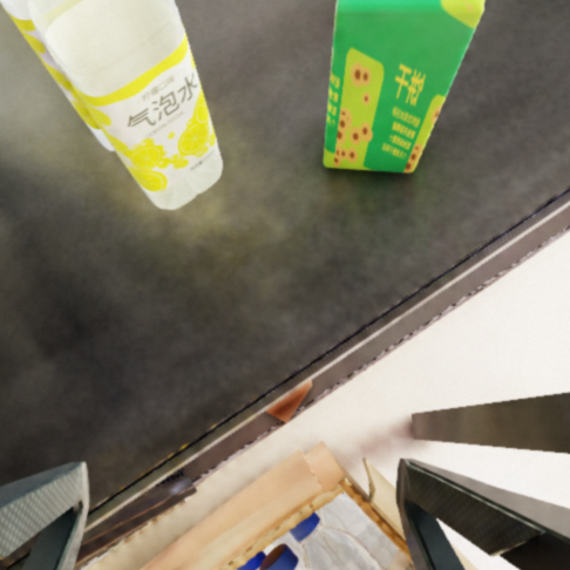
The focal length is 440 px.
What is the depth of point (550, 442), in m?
0.34
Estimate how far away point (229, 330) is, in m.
0.26
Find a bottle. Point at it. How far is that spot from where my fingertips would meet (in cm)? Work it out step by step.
Where the fingertips would meet: at (244, 487), depth: about 12.8 cm
Bottle: at (135, 56), depth: about 17.6 cm
Forward = object depth - fingertip depth = 17.6 - 12.8 = 4.8 cm
Right of the fingertips: about -4.3 cm
Down from the fingertips: about -15.1 cm
Total distance = sqrt(forward^2 + right^2 + down^2) = sqrt(4.8^2 + (-4.3)^2 + (-15.1)^2) = 16.4 cm
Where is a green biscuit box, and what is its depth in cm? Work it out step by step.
Pixel: (387, 75)
Edge pixels: (330, 63), (456, 73)
Size in pixels = sqrt((456 - 330)^2 + (73 - 63)^2) = 126 px
Physical size: about 5.4 cm
Distance from the camera = focal length * physical size / size in pixels = 440 * 5.4 / 126 = 18.9 cm
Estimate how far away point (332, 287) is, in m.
0.26
